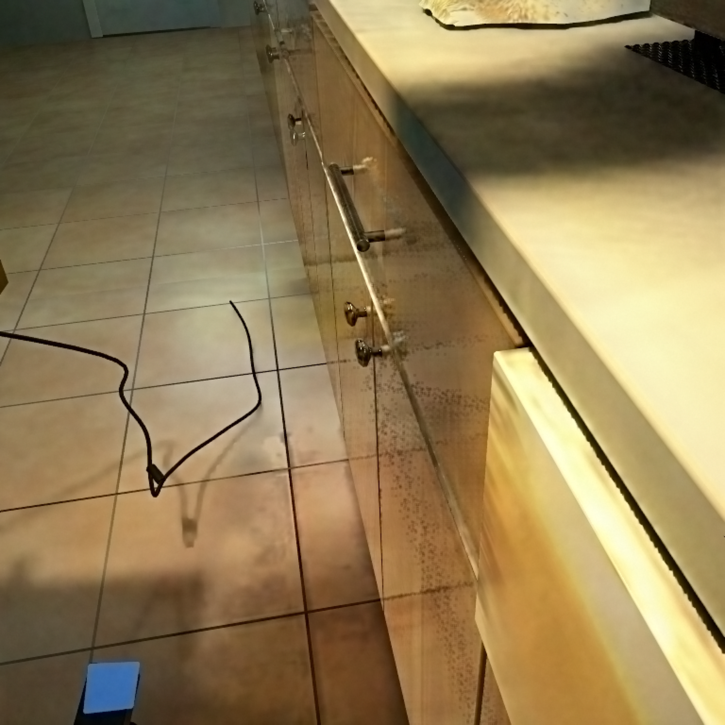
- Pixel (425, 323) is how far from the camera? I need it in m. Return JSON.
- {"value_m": 0.523}
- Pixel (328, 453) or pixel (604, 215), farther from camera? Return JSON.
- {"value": "pixel (328, 453)"}
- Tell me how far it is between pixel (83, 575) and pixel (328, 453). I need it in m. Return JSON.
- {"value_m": 0.534}
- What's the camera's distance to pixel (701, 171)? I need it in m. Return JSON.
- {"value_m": 0.360}
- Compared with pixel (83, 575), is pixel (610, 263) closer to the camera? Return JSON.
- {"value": true}
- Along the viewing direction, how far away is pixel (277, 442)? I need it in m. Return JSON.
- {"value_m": 1.599}
